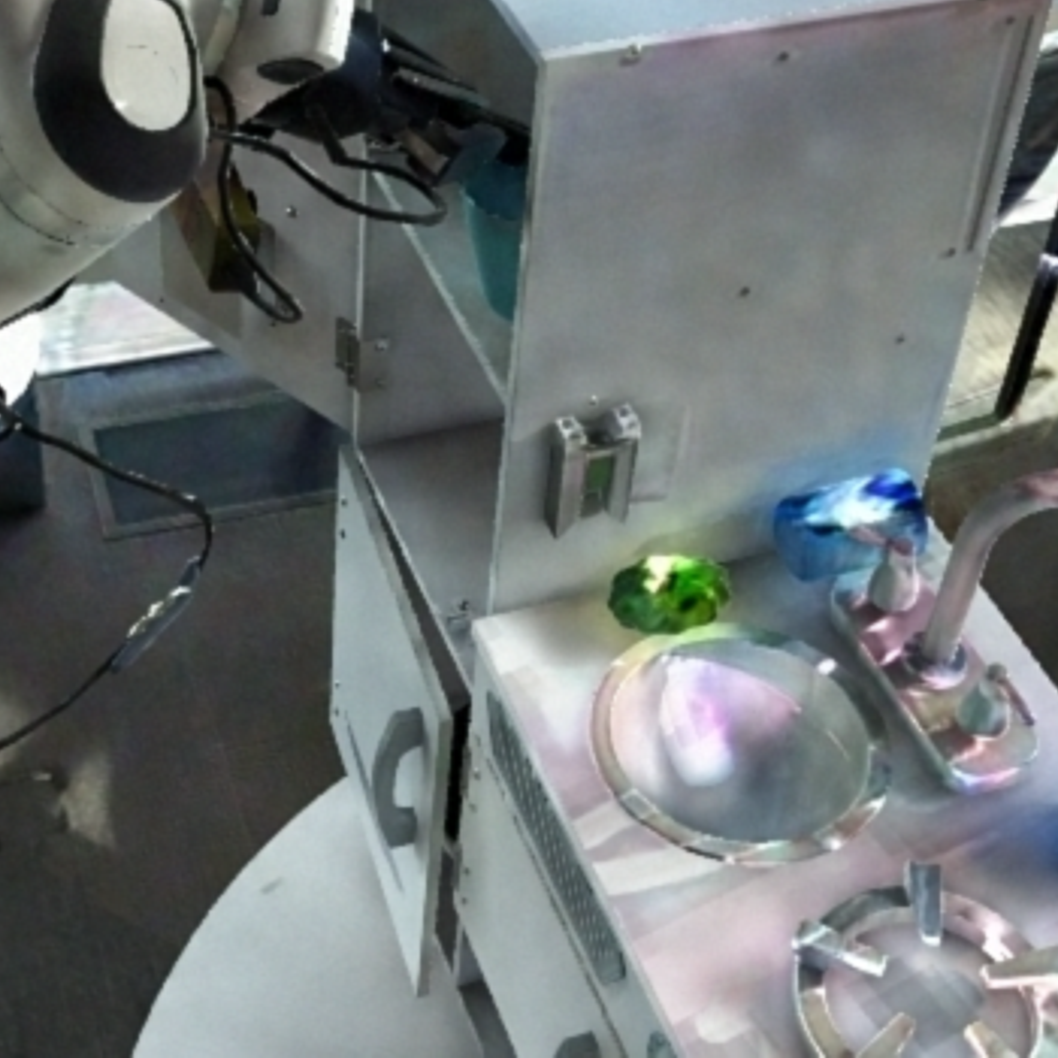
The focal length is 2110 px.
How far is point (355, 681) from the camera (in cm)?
151.8
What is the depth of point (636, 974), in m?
1.06
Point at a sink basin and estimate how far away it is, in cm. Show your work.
Pixel: (781, 790)
Edges: (590, 743), (891, 743)
Apparent span = 891 - 590 = 301 px
Actual span: about 16.7 cm
Depth = focal length * actual span / apparent span = 2110 * 16.7 / 301 = 117.1 cm
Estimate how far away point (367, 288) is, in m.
1.36
